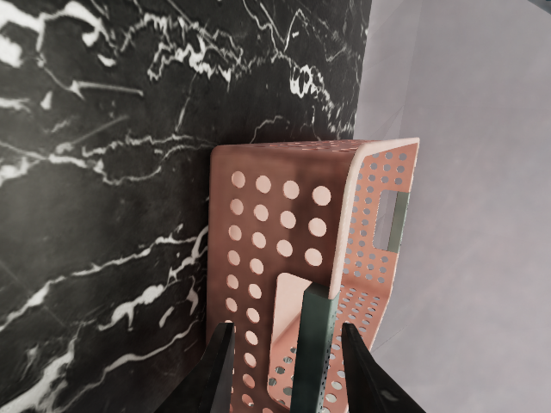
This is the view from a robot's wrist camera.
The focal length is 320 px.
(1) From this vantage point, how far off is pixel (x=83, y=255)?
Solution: Approx. 0.120 meters.
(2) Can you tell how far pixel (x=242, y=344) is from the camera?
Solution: Approx. 0.182 meters.
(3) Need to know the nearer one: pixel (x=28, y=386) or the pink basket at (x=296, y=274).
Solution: Pixel (x=28, y=386).
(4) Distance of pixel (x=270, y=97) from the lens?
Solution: Approx. 0.218 meters.
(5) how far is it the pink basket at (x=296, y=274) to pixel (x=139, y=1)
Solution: Approx. 0.132 meters.
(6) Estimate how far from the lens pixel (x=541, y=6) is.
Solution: Approx. 0.196 meters.
